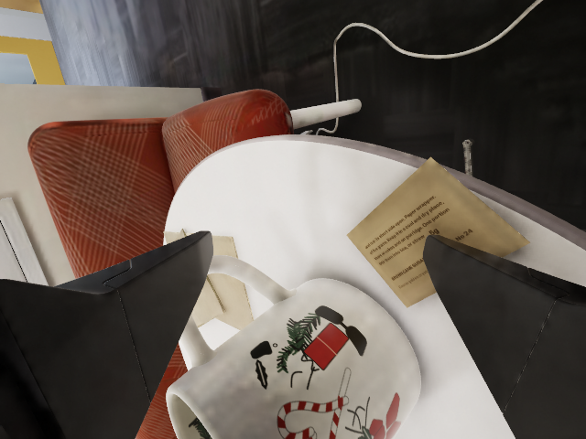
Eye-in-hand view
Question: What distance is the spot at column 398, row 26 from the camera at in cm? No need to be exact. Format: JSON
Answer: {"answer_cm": 75}

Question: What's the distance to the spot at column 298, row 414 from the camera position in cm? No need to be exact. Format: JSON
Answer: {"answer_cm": 11}

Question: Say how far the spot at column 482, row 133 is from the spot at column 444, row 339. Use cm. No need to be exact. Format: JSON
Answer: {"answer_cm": 72}

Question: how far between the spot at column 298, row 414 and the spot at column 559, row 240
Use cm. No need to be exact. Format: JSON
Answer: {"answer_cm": 12}

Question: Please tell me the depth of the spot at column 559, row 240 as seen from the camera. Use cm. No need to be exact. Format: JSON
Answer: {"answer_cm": 10}

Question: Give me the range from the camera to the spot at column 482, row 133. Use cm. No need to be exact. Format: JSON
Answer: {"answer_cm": 69}

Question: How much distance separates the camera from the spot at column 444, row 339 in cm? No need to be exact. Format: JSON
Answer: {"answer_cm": 14}

